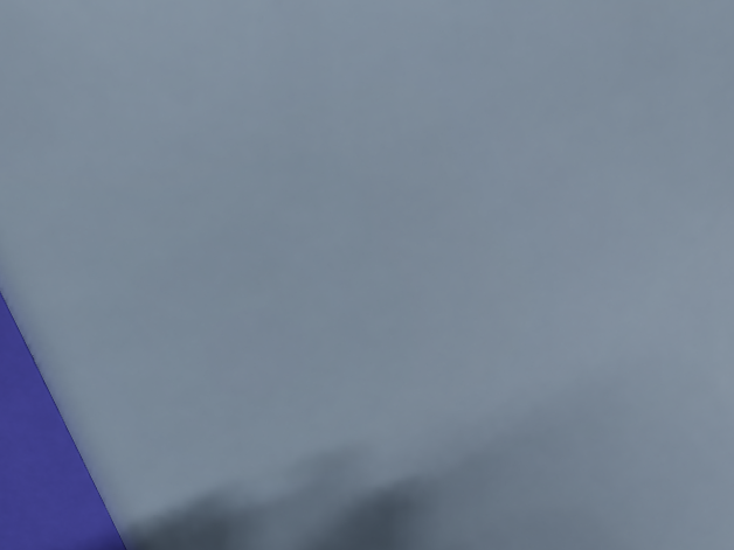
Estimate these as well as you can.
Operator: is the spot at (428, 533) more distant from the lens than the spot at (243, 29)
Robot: yes
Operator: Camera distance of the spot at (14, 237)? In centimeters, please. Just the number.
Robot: 20.2
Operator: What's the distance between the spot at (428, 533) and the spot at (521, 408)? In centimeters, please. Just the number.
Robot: 3.4
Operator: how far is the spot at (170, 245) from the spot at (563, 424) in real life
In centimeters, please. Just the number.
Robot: 8.5
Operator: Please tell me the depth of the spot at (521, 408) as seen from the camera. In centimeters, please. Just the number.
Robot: 21.9
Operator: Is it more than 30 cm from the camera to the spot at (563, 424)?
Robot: no
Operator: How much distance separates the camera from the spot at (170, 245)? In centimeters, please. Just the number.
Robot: 20.4
